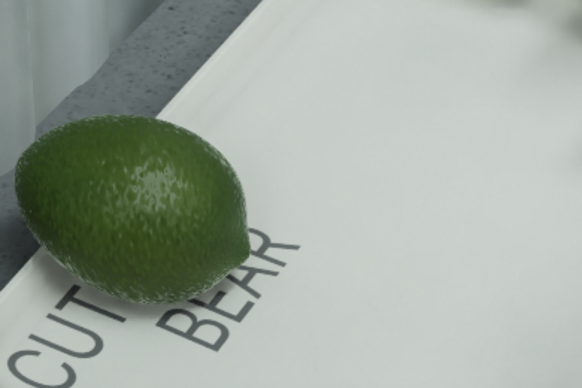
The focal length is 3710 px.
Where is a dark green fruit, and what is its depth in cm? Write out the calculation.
Position in the image: (175, 214)
Edge pixels: (24, 220), (246, 198)
Apparent size = sqrt((246 - 24)**2 + (220 - 198)**2) = 223 px
Physical size ~ 8.0 cm
Depth = focal length * physical size / apparent size = 3710 * 8.0 / 223 = 133.1 cm
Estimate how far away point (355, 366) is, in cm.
133.1
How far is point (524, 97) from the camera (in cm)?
146.0
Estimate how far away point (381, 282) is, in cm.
136.8
